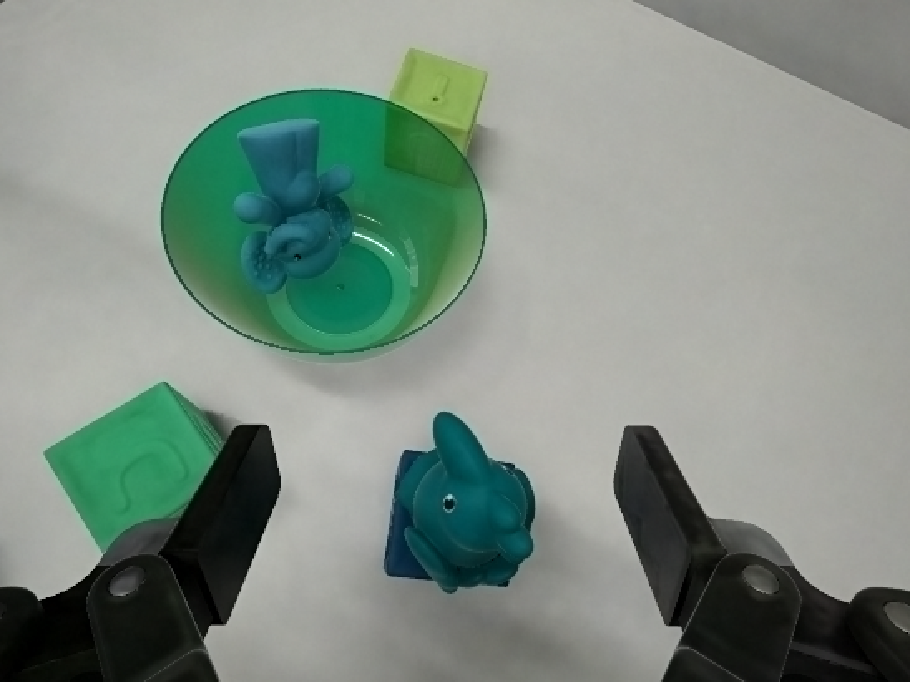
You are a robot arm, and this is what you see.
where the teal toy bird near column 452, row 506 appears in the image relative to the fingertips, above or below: below
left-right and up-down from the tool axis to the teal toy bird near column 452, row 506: right 0 centimeters, down 5 centimeters
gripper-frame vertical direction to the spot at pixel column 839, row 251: down
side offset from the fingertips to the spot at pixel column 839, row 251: right 31 centimeters
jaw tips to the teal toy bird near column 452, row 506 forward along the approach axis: 2 centimeters
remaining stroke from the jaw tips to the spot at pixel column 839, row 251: 27 centimeters
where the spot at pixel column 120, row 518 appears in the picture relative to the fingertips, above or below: below
